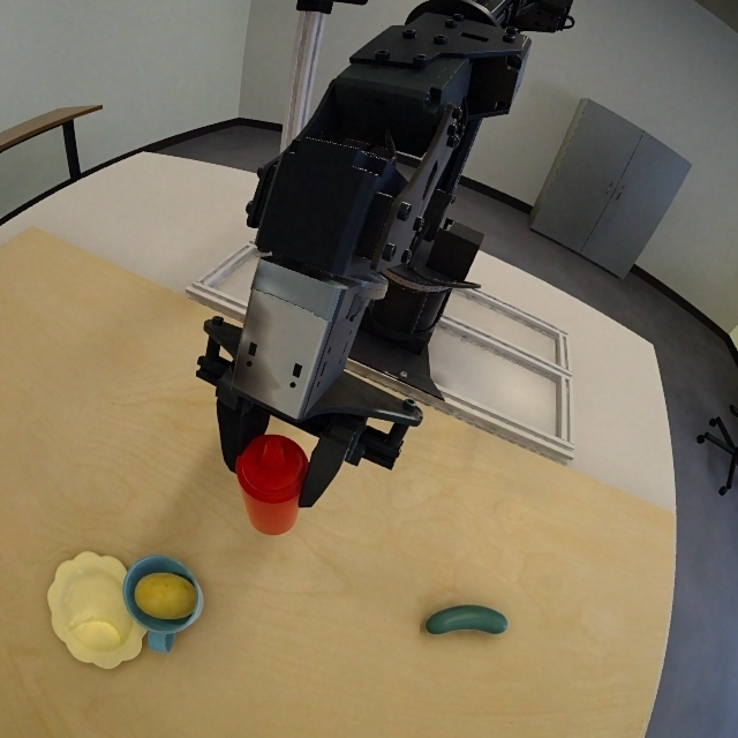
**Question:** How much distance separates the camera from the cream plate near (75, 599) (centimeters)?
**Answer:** Around 17.9 cm.

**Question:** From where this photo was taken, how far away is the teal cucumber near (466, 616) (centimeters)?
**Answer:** I'd estimate 22.6 cm.

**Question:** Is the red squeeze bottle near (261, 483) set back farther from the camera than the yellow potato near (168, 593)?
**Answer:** no

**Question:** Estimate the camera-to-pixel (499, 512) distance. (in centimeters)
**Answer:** Around 31.7 cm.

